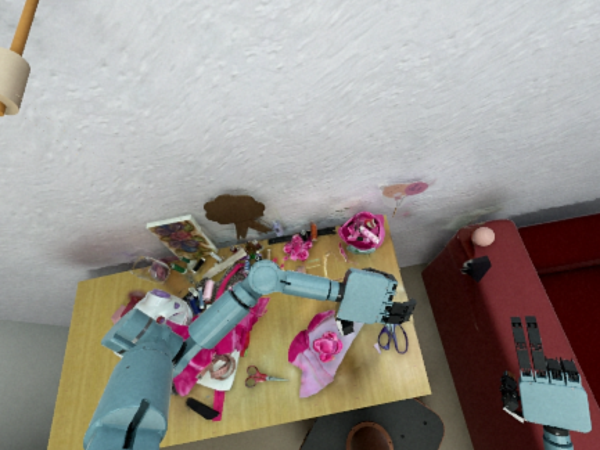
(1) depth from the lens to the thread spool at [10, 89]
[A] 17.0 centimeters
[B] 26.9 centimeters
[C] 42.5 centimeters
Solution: B
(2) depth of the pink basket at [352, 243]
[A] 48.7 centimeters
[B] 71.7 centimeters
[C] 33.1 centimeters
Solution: B
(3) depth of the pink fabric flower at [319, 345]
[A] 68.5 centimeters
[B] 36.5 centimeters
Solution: A
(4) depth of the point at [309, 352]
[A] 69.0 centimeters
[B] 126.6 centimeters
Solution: A
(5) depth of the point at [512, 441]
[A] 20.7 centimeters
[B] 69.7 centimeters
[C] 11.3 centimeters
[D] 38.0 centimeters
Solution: B
